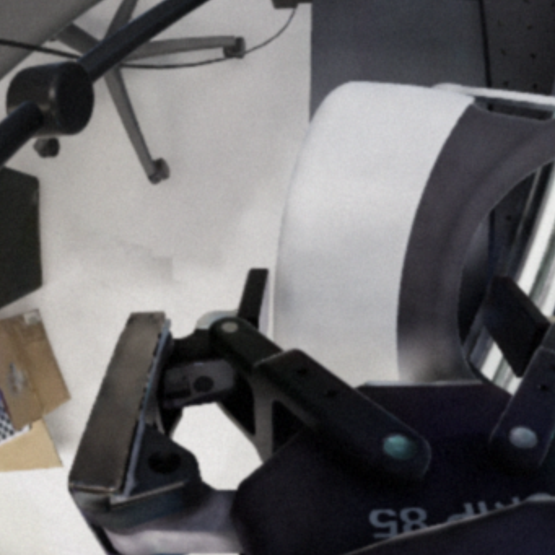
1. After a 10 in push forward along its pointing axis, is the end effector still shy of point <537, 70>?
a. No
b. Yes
a.
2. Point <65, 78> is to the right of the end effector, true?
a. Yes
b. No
b.
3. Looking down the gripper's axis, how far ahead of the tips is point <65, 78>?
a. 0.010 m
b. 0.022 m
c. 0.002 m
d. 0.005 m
b.
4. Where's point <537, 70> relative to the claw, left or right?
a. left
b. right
b.
